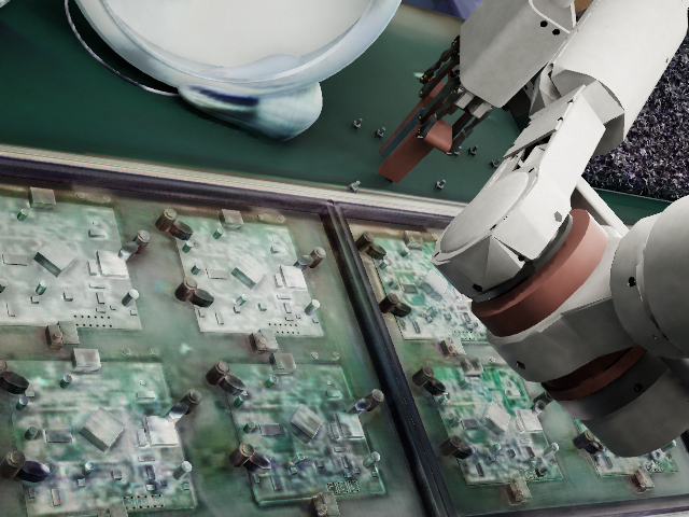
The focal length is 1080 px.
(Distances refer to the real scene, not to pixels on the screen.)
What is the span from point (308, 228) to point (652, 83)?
0.333m

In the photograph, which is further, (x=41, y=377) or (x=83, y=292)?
(x=83, y=292)

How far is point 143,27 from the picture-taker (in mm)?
815

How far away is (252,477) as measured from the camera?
0.655 meters

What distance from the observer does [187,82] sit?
31.24 inches

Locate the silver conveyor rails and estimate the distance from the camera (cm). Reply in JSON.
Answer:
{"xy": [223, 179], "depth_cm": 78.8}

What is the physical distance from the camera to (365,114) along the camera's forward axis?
3.100ft

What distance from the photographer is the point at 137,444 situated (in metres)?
0.624

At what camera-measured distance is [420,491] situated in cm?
72.2

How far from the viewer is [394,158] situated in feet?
2.838

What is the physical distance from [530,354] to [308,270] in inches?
13.32

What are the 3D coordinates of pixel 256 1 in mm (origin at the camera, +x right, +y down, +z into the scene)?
(-66, -193, 809)

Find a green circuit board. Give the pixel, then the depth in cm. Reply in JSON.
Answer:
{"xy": [512, 451], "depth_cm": 79.4}

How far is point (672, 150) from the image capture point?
3.797 ft

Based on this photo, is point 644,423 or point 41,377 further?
point 41,377

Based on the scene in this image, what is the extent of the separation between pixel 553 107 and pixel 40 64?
39.5cm

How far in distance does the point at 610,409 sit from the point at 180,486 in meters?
0.266

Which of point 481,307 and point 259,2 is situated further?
point 259,2

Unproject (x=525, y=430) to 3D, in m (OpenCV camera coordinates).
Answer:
(0.138, 0.130, 0.818)
